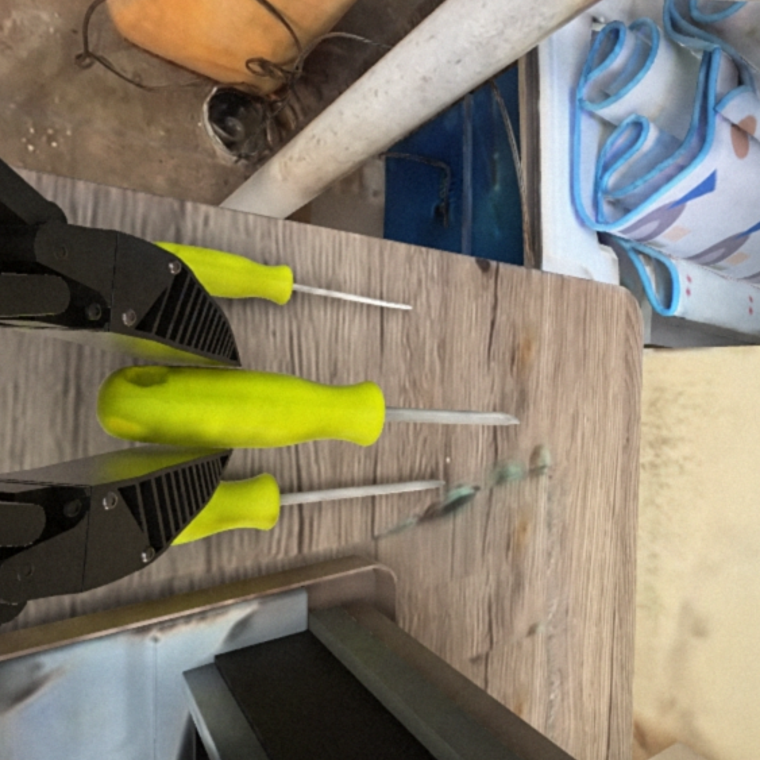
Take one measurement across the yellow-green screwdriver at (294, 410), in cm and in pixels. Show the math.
Real size ~ 15.5 cm
Edge pixels: (97, 401), (518, 421)
Size in the image = sqrt((518 - 97)**2 + (421 - 401)**2) = 421 px
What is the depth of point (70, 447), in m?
0.209
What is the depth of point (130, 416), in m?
0.153
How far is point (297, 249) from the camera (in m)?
0.262
